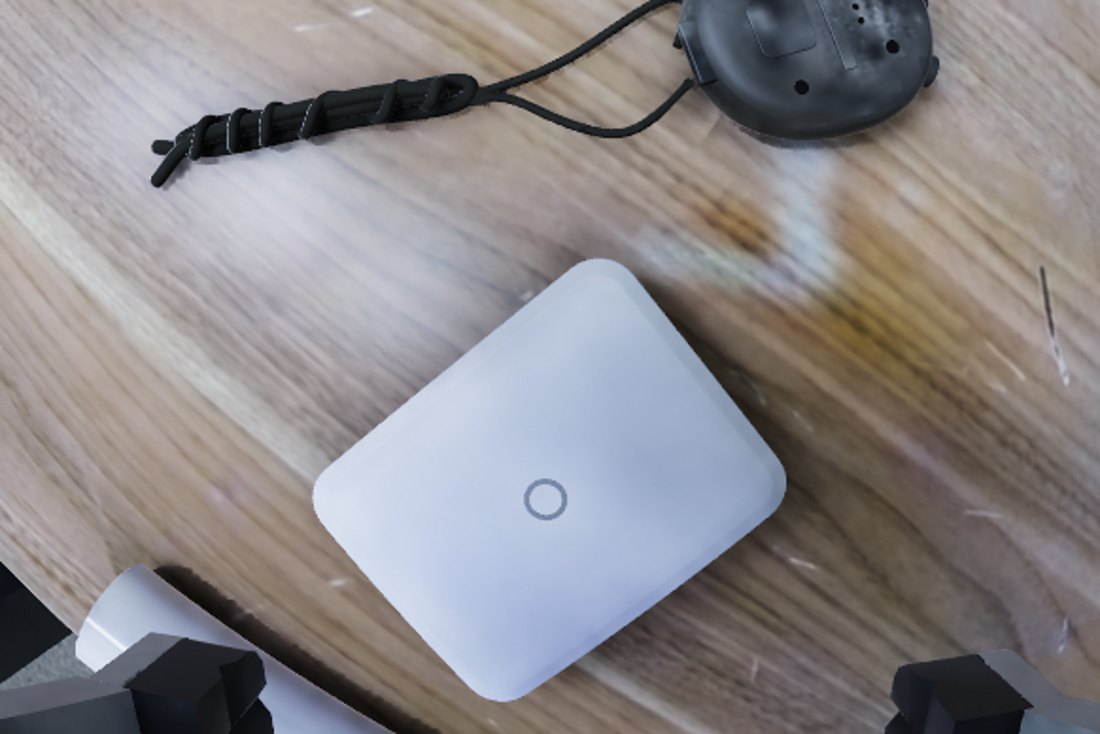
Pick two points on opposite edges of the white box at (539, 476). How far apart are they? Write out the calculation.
Actual span ≈ 7.6 cm
Edges: (450, 365), (646, 609)
Apparent span = √((646 − 450)² + (609 − 365)²) = 313 px
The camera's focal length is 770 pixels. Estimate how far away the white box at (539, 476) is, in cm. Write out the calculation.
Distance from the camera = focal length × actual span ÷ apparent span = 770 × 7.6 ÷ 313 = 18.7 cm
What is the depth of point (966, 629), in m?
0.21
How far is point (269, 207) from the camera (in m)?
0.20
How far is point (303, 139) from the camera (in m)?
0.19
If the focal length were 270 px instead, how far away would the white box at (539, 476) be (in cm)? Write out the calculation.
Distance from the camera = focal length × actual span ÷ apparent span = 270 × 7.6 ÷ 313 = 6.6 cm
